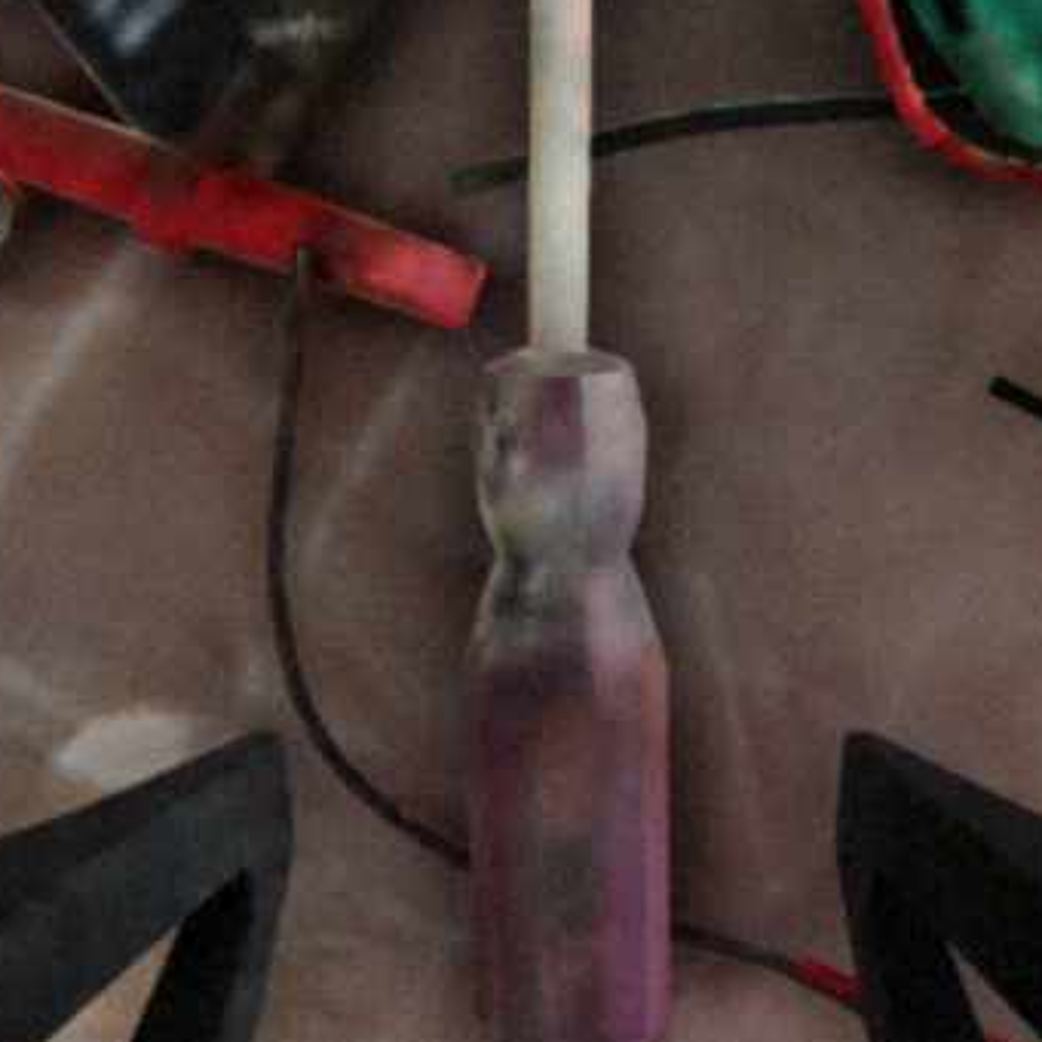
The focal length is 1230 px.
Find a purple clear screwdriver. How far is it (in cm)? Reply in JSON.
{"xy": [550, 415], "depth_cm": 12.2}
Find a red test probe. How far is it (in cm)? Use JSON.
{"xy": [176, 185], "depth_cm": 13.8}
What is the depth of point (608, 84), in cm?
14.8
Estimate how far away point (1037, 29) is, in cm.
13.0
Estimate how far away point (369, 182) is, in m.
0.15
